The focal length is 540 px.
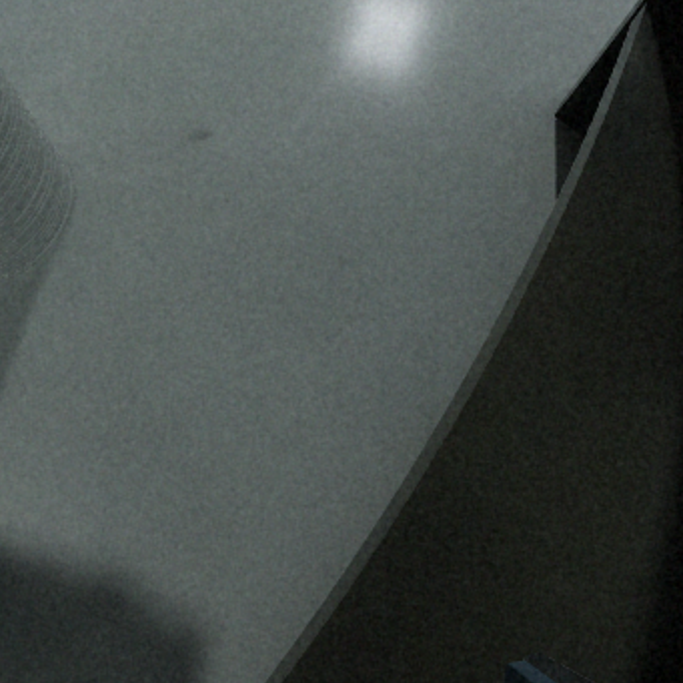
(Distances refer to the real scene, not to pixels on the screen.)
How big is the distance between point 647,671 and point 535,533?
0.08 m

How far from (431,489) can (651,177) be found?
6.00 inches

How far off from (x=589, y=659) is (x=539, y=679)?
114mm

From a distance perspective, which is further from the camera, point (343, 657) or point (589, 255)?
point (589, 255)

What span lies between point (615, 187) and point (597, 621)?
15.2cm

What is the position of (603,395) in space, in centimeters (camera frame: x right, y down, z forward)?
(8.6, 1.5, 16.2)

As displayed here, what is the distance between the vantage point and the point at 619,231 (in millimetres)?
177

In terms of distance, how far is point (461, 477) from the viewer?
0.15 m

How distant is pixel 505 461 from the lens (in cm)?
15.2

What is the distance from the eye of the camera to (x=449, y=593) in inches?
5.58

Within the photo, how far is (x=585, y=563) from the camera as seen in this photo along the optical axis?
149 millimetres

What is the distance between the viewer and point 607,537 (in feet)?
0.50

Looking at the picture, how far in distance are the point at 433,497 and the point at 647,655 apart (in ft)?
0.34

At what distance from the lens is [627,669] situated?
0.469 ft

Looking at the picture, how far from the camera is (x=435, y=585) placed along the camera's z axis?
0.14 m

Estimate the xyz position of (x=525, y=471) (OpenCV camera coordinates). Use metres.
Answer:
(0.056, 0.037, 0.153)

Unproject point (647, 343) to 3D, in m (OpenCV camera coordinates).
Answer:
(0.108, -0.002, 0.169)

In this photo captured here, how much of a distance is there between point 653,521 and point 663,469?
0.02 metres

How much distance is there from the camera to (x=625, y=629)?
0.15 metres
